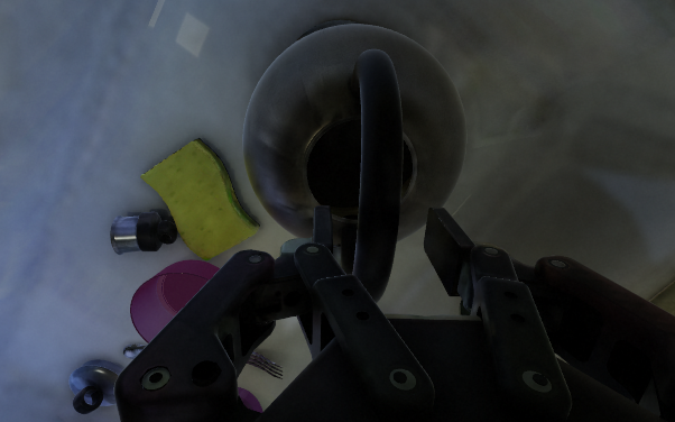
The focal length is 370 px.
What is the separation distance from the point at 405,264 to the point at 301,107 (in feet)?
0.84

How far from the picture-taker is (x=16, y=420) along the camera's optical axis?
44.7 cm

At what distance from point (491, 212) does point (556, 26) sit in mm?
182

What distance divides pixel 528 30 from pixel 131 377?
1.091 feet

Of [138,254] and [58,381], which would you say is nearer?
[138,254]

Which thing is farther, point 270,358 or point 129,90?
point 270,358

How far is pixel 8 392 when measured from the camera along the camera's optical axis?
1.510 feet

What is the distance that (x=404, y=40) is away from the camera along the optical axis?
26.4cm

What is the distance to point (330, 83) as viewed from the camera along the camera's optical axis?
0.24m

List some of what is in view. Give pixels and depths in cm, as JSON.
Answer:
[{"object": "small cylinder", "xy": [147, 239], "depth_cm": 36.9}, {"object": "metal kettle lid", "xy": [92, 383], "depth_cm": 46.6}, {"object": "yellow sponge", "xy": [210, 218], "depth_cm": 37.9}]

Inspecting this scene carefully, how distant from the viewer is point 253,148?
268mm

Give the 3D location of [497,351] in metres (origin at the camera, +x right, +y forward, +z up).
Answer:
(0.033, 0.080, -0.029)

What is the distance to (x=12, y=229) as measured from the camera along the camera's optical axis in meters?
0.34

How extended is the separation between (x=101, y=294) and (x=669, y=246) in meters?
0.55

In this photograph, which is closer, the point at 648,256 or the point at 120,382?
the point at 120,382

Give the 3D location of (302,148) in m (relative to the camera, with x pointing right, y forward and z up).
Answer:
(-0.025, 0.245, 0.042)

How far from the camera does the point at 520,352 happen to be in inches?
3.12

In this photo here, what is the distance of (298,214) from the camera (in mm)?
272
